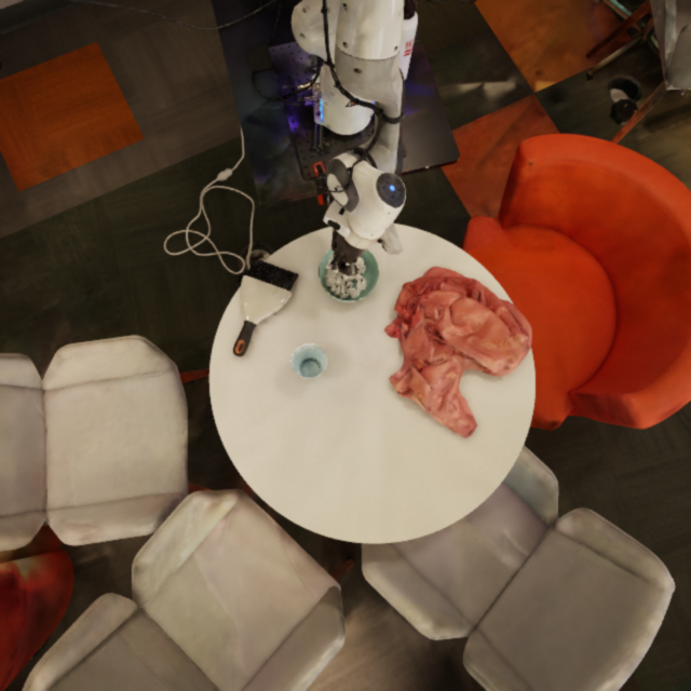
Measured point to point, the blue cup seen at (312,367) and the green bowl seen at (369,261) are 1 foot apart.
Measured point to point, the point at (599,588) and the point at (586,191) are 4 feet apart.
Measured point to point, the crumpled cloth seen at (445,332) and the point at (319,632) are 3 feet apart.
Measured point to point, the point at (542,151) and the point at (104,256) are 6 feet apart.
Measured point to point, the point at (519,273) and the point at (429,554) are 3 feet apart.
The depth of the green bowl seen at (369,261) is 5 feet.
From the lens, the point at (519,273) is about 6 feet away.
